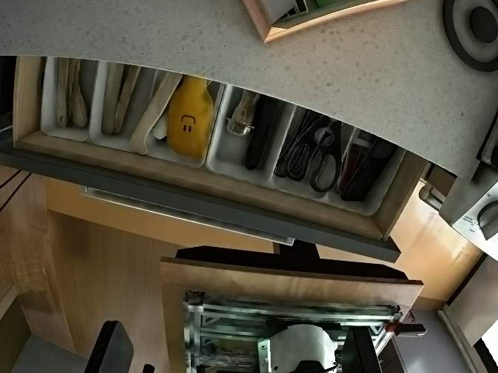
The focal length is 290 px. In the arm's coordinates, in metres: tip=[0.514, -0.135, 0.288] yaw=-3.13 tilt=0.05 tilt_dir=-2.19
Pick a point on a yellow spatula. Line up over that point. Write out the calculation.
Yellow spatula: pixel (186, 103)
Where the gripper would land: (246, 132)
Error right in the picture ≈ -0.078 m
Error up in the picture ≈ 0.048 m
Picture right, in the arm's axes = (cos(yaw), sin(yaw)) = (cos(-3.13), sin(-3.13)) = (-1.000, -0.012)
Picture up, in the arm's axes = (-sin(yaw), cos(yaw)) = (0.012, -1.000)
Move = error right × picture right + error up × picture up = -0.078 × (-1.000, -0.012) + 0.048 × (0.012, -1.000) = (0.079, -0.047) m
Target = tip + move = (0.514, -0.135) + (0.079, -0.047) = (0.593, -0.182) m
Length of the move = √(0.079² + (-0.047)²) = 0.092 m
Lined up before the move (within 0.02 m)? 0.092 ≥ 0.02, so no
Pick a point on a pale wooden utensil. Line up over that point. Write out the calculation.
Pale wooden utensil: pixel (162, 91)
Where the gripper would land: (246, 132)
Error right in the picture ≈ -0.111 m
Error up in the picture ≈ 0.067 m
Picture right, in the arm's axes = (cos(yaw), sin(yaw)) = (cos(-3.13), sin(-3.13)) = (-1.000, -0.012)
Picture up, in the arm's axes = (-sin(yaw), cos(yaw)) = (0.012, -1.000)
Move = error right × picture right + error up × picture up = -0.111 × (-1.000, -0.012) + 0.067 × (0.012, -1.000) = (0.112, -0.066) m
Target = tip + move = (0.514, -0.135) + (0.112, -0.066) = (0.626, -0.201) m
Length of the move = √(0.112² + (-0.066)²) = 0.130 m
Lined up before the move (within 0.02 m)? 0.130 ≥ 0.02, so no
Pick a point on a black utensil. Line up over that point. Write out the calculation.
Black utensil: pixel (372, 164)
Where the gripper would land: (246, 132)
Error right in the picture ≈ 0.194 m
Error up in the picture ≈ -0.045 m
Picture right, in the arm's axes = (cos(yaw), sin(yaw)) = (cos(-3.13), sin(-3.13)) = (-1.000, -0.012)
Picture up, in the arm's axes = (-sin(yaw), cos(yaw)) = (0.012, -1.000)
Move = error right × picture right + error up × picture up = 0.194 × (-1.000, -0.012) + (-0.045) × (0.012, -1.000) = (-0.195, 0.043) m
Target = tip + move = (0.514, -0.135) + (-0.195, 0.043) = (0.319, -0.092) m
Length of the move = √((-0.195)² + 0.043²) = 0.200 m
Lined up before the move (within 0.02 m)? 0.200 ≥ 0.02, so no
